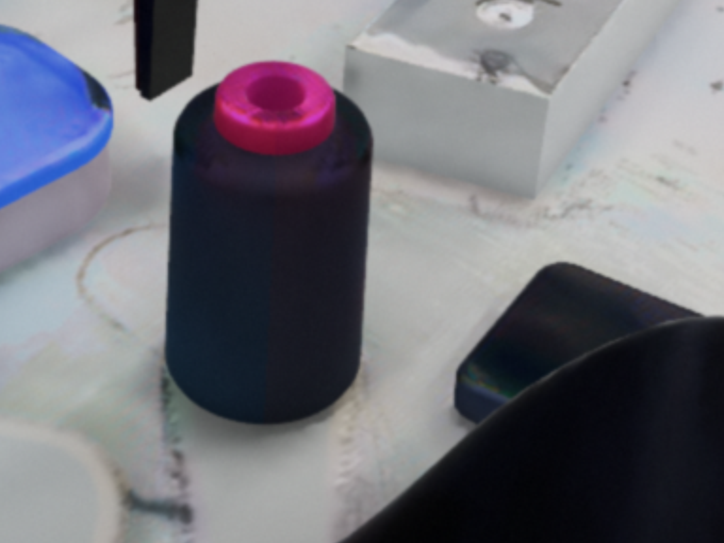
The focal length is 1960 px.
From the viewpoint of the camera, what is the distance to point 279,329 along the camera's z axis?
0.598 meters

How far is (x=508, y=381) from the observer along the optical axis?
24.57 inches

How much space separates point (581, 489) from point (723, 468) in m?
0.035

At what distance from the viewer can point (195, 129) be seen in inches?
22.91

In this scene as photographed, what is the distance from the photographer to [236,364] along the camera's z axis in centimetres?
60.8

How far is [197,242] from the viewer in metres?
0.588

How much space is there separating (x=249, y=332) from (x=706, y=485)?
0.564 ft

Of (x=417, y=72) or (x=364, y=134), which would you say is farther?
(x=417, y=72)

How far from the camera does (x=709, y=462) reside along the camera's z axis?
48.2 cm

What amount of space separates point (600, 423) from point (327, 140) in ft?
0.435

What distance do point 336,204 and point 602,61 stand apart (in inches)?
7.97

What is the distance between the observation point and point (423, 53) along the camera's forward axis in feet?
2.325

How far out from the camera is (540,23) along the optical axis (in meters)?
0.728

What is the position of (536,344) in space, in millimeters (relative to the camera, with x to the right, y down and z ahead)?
(57, 24, 639)

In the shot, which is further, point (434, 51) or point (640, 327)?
point (434, 51)

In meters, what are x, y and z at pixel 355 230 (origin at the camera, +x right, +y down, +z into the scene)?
(-0.002, -0.012, 0.593)

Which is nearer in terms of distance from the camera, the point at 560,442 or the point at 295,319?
the point at 560,442

